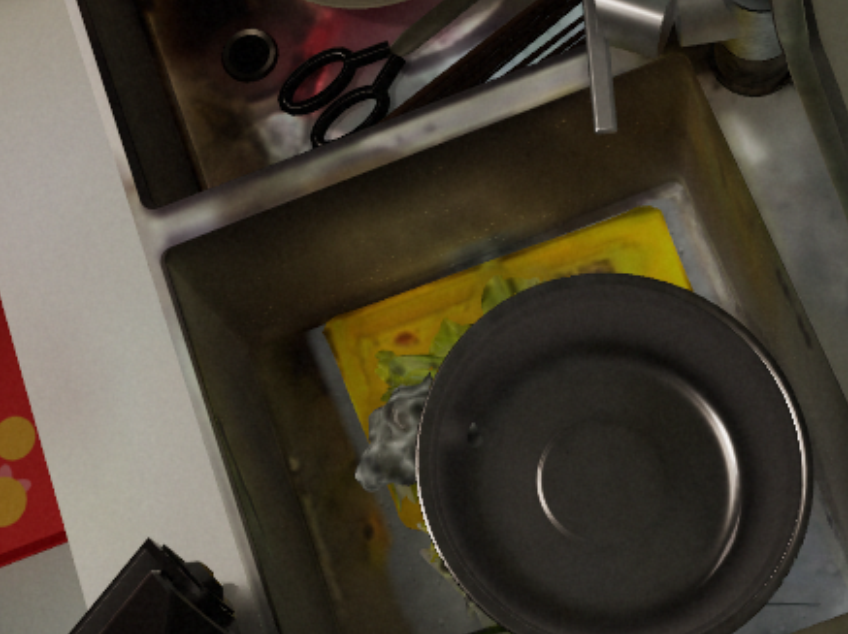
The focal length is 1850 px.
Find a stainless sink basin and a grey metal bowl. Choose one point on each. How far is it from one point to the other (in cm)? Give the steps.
Stainless sink basin: pixel (422, 235), depth ≈ 117.7 cm
Grey metal bowl: pixel (594, 508), depth ≈ 115.8 cm
Difference in the image plane ≈ 20.1 cm
Depth difference = 117.7 - 115.8 = 1.9 cm
Distance = √(difference in the image plane² + depth difference²) = √(20.1² + 1.9²) = 20.2 cm
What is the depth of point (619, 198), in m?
1.230
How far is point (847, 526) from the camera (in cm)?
109.5
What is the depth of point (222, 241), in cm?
108.6
